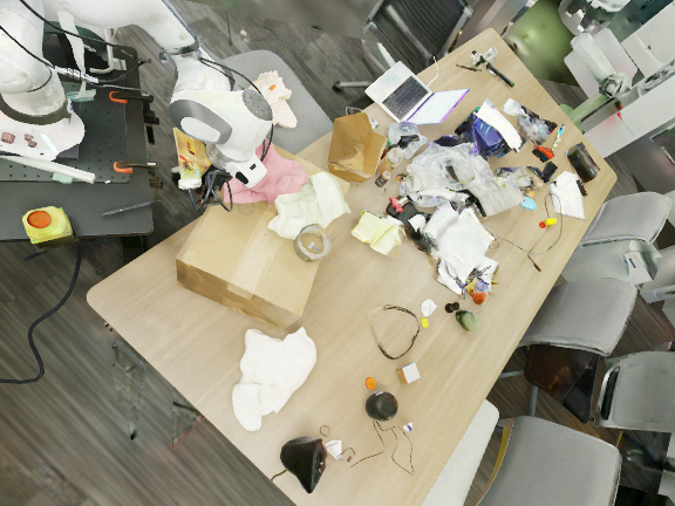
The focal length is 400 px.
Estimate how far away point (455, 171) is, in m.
1.661
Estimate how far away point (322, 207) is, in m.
1.182
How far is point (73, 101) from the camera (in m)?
1.079
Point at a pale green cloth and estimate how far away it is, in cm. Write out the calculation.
Position in the image: (321, 202)
Opposite edges: (272, 229), (340, 187)
Apparent size = √((340 − 272)² + (229 − 187)²) = 80 px
Physical size ≈ 24.9 cm
Depth = focal length × physical size / apparent size = 400 × 24.9 / 80 = 124.5 cm
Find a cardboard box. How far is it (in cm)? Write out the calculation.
Position in the image: (226, 254)
Opposite edges: (193, 230), (312, 282)
Apparent size = √((312 − 193)² + (282 − 230)²) = 130 px
Physical size ≈ 34.0 cm
Depth = focal length × physical size / apparent size = 400 × 34.0 / 130 = 104.6 cm
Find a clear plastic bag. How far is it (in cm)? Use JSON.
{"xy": [458, 162], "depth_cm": 167.2}
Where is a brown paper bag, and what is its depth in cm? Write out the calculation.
Position in the image: (355, 141)
Opposite edges: (351, 181), (364, 112)
Apparent size = √((364 − 351)² + (181 − 112)²) = 70 px
Physical size ≈ 27.2 cm
Depth = focal length × physical size / apparent size = 400 × 27.2 / 70 = 155.4 cm
